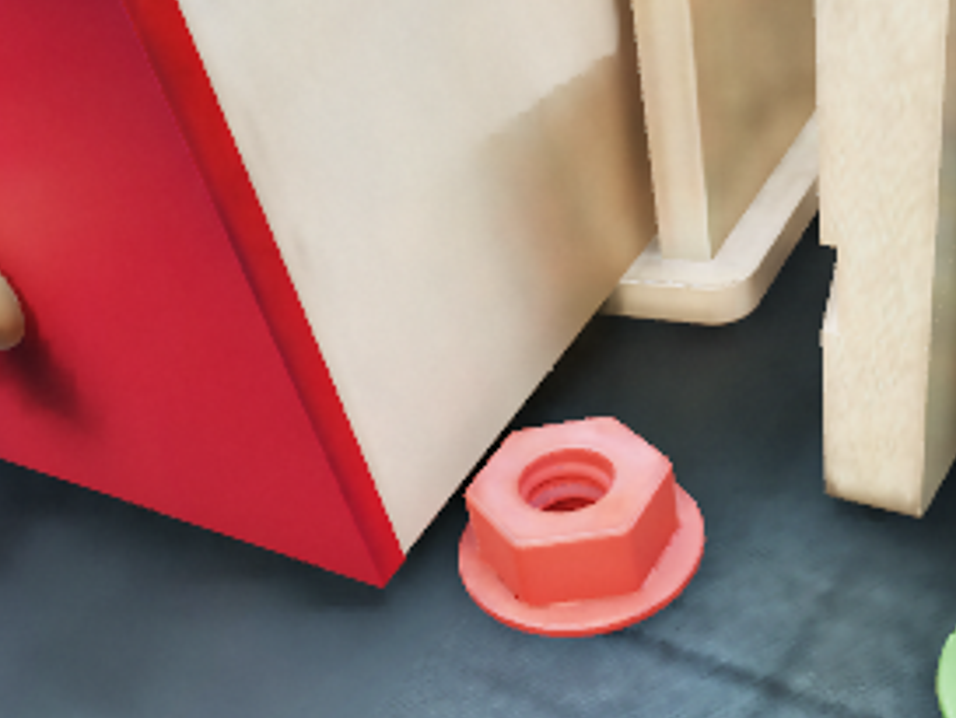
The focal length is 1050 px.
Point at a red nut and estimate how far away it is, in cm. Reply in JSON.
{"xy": [614, 548], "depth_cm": 13.2}
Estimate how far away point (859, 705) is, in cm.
12.0
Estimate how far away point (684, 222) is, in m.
0.18
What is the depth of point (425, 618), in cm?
14.8
